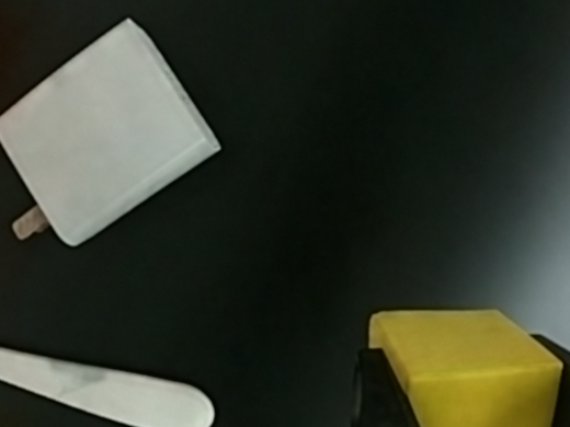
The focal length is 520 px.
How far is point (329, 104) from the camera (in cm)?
15.9
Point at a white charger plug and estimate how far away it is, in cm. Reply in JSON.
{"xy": [128, 96], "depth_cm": 13.2}
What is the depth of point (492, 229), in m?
0.16
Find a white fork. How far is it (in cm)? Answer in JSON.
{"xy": [169, 411], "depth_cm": 17.1}
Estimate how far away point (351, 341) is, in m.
0.17
